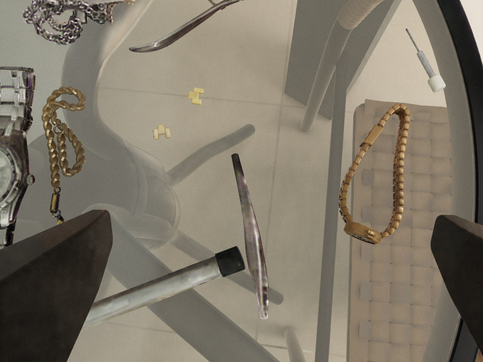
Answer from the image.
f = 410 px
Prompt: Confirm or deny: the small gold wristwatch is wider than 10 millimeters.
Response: yep

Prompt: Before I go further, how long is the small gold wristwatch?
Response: I'd guess 69 millimeters.

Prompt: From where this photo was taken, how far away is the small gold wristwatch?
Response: Roughly 241 millimeters from the viewpoint.

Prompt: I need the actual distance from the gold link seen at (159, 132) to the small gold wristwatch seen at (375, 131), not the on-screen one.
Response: Best guess: 131 millimeters.

